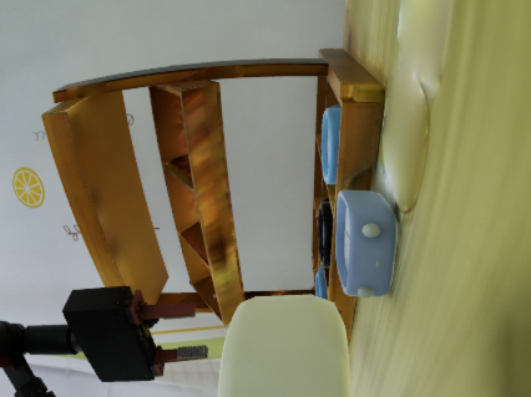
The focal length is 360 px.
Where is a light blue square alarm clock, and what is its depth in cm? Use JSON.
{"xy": [364, 232], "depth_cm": 28.4}
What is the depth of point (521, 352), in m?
0.125
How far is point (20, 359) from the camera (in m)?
0.350
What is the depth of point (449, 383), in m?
0.193
